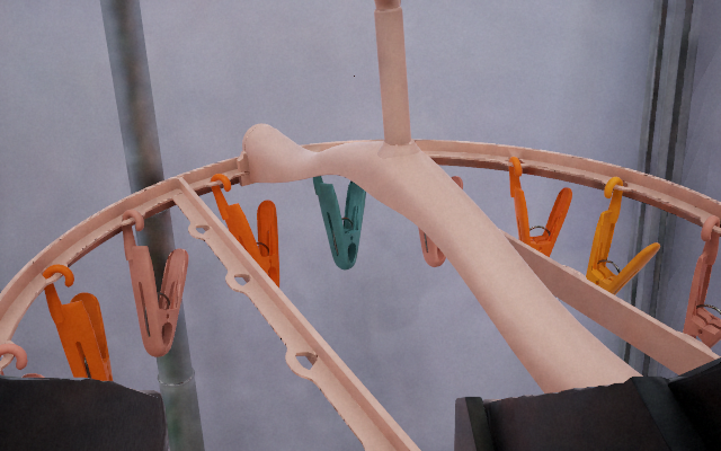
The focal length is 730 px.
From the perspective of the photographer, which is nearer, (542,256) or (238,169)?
(542,256)

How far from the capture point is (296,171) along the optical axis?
1.204ft

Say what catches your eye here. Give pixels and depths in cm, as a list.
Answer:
- pink round clip hanger (570, 360): 21.1 cm

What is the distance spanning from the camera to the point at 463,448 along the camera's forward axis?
10.4cm

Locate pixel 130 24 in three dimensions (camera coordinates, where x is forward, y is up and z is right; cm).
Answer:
(38.2, 10.6, -12.1)

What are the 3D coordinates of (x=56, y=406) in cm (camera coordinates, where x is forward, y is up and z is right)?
(7.3, -1.8, -3.0)

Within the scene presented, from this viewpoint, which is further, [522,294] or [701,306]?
[701,306]

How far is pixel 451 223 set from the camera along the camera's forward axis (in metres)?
0.252

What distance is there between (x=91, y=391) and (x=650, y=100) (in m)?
0.675

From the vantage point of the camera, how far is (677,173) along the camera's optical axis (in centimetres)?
68.7

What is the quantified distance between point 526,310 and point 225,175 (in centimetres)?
25.0

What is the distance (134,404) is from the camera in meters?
0.096

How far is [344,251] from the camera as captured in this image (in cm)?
46.9

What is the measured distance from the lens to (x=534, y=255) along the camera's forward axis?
31.3 cm

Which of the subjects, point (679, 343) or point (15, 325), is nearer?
point (679, 343)

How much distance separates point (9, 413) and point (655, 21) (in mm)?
684

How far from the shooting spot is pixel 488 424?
0.098 metres
